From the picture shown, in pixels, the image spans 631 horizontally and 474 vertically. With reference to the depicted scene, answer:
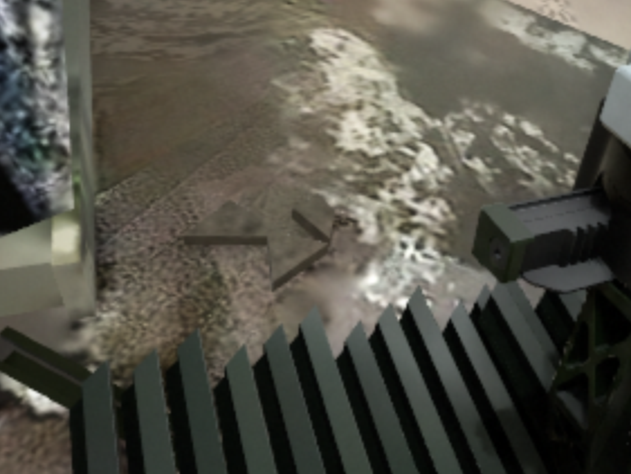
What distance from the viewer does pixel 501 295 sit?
0.225 meters

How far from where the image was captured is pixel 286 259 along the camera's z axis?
9.68 inches

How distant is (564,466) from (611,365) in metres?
0.049

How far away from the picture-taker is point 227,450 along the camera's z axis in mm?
198

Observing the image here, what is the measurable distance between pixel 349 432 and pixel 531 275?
10.2 cm

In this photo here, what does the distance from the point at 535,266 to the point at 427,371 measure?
0.368 feet

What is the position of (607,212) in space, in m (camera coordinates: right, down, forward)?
(0.058, -0.005, 0.117)

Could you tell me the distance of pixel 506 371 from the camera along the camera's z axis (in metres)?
0.214

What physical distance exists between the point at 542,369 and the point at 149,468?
126 mm

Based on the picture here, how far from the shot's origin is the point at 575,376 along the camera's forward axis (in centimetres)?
13.2

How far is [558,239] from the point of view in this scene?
114mm

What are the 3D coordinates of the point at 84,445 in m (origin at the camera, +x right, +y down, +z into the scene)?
(-0.066, 0.061, 0.197)

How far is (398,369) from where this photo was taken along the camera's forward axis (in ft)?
0.701

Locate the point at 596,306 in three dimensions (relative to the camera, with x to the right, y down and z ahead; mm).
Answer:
(57, 14, 122)

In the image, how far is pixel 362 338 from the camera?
0.221 metres

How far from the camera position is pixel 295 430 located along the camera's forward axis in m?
0.197

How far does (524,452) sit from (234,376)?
97 millimetres
